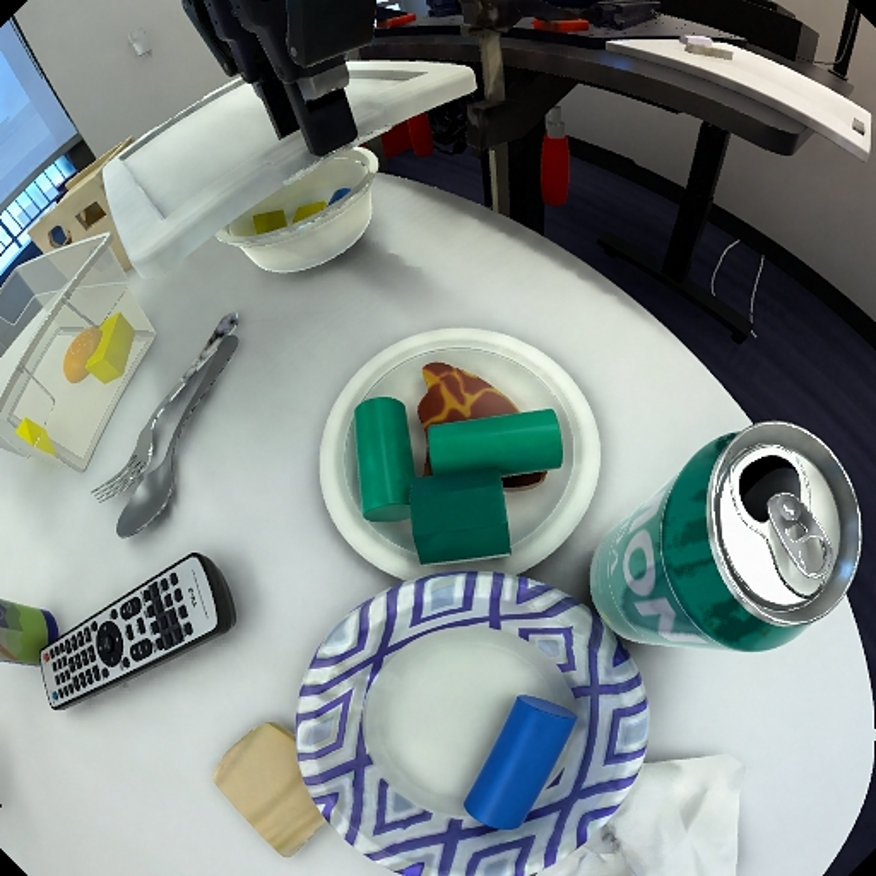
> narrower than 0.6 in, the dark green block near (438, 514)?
nope
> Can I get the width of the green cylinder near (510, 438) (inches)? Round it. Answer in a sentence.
That'd be about 1 in.
